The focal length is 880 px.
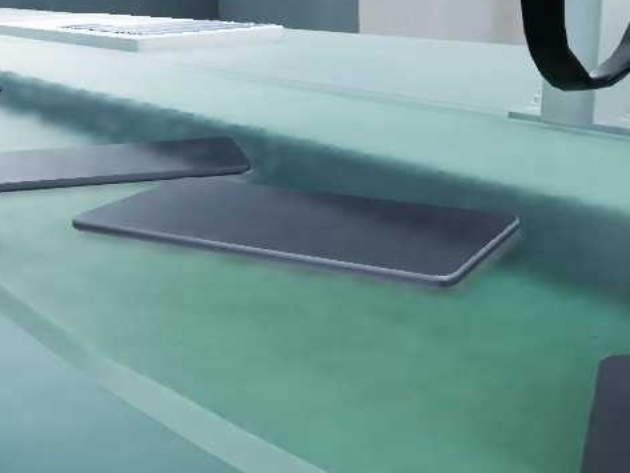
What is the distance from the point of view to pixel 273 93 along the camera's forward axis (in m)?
0.751

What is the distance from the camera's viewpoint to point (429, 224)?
35.2 centimetres

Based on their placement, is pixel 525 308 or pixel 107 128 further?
pixel 107 128

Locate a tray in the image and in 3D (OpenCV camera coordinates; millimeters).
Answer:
(161, 37), at (-193, -251, 1109)

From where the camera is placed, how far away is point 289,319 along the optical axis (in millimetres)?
277

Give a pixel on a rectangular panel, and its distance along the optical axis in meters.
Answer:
(402, 232), 0.343 meters

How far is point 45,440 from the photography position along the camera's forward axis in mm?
200

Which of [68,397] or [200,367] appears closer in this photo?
[68,397]

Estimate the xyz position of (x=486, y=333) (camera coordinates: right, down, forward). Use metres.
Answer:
(0.051, 0.029, 0.262)

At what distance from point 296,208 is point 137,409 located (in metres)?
0.182

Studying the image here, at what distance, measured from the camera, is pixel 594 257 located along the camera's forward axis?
32.6 cm

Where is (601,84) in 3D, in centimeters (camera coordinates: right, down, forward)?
(5.3, -2.8, 16.3)

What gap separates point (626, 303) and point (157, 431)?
16.2 centimetres

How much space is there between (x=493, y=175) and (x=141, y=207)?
181 millimetres

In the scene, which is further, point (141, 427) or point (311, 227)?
point (311, 227)

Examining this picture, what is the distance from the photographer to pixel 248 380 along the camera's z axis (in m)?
0.237

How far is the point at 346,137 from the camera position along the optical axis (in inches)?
21.93

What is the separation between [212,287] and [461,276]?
86mm

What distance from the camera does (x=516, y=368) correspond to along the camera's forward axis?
0.240 m
